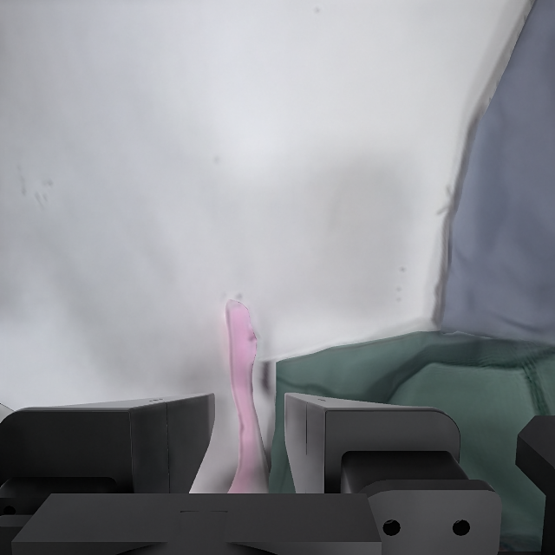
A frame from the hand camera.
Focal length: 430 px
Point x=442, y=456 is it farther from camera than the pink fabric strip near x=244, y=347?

no

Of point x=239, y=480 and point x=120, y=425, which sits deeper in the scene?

point x=239, y=480

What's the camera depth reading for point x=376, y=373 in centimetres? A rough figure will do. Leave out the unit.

18

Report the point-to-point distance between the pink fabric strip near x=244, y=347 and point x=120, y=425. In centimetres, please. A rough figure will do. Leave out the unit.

10

